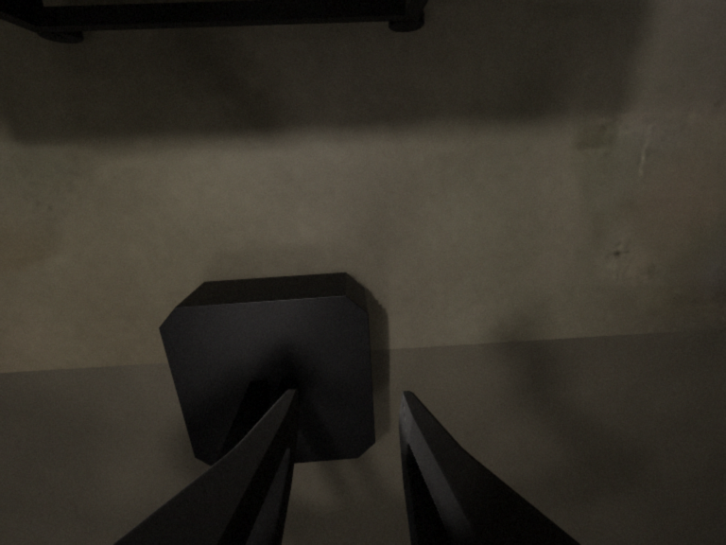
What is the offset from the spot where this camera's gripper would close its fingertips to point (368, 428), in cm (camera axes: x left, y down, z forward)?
(-2.1, 47.4, 102.4)

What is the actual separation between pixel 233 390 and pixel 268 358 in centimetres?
16.2

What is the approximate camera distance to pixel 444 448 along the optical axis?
7.2 centimetres

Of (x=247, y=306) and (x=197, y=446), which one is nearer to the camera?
(x=247, y=306)

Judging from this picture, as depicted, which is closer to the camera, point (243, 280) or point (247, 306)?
point (247, 306)

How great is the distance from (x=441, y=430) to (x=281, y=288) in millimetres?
1019

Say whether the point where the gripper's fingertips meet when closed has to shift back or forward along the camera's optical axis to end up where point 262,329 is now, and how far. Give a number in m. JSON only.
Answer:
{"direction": "forward", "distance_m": 0.891}

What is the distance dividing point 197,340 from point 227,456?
105.2 cm

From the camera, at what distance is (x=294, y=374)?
3.450 ft

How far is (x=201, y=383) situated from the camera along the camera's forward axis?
1.05m

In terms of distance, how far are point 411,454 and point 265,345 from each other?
0.98 metres

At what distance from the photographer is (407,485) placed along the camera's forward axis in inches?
3.64

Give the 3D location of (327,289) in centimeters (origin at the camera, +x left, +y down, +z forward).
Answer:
(10.7, 5.0, 103.2)

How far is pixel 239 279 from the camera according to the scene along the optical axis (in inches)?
45.72

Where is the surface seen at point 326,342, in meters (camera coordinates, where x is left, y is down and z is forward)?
(0.109, 0.211, 1.022)

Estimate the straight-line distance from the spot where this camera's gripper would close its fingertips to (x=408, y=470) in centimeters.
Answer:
2.5

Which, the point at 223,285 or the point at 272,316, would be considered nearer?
the point at 272,316

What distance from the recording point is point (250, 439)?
73 mm

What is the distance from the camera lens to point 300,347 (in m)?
1.02

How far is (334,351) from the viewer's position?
40.65 inches

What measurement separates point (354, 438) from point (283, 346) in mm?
413

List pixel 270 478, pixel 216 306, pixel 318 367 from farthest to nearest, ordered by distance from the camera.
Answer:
1. pixel 318 367
2. pixel 216 306
3. pixel 270 478

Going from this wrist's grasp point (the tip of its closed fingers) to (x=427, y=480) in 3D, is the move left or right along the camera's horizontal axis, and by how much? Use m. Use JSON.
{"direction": "right", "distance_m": 0.018}

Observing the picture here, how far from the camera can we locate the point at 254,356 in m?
1.02

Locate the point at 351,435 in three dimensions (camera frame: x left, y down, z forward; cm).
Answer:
(3.9, 54.4, 113.8)

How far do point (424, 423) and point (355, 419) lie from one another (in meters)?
1.13

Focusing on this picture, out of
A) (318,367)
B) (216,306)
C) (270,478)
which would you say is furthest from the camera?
(318,367)
